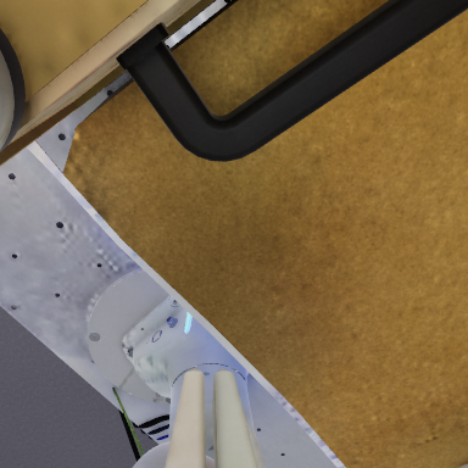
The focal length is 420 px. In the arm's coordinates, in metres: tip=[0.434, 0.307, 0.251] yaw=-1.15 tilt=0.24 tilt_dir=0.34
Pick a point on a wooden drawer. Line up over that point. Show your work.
Wooden drawer: pixel (339, 63)
Going straight down, the gripper lands at: (192, 131)
Offset right in the picture ≈ 0.075 m
Offset up in the picture ≈ 0.070 m
Picture right, in the arm's axes = (cos(yaw), sin(yaw)) = (cos(-1.15), sin(-1.15)) = (0.408, -0.913)
Picture up, in the arm's axes = (-sin(yaw), cos(yaw)) = (0.913, 0.408)
Move = offset right · picture right + offset up · picture up = 0.075 · (0.408, -0.913) + 0.070 · (0.913, 0.408) = (0.095, -0.040) m
New position = tip + move = (0.434, 0.307) + (0.095, -0.040) = (0.529, 0.267) m
Length of the move = √(0.095² + (-0.040)²) = 0.103 m
Lined up already (within 0.02 m)? 0.103 ≥ 0.02, so no
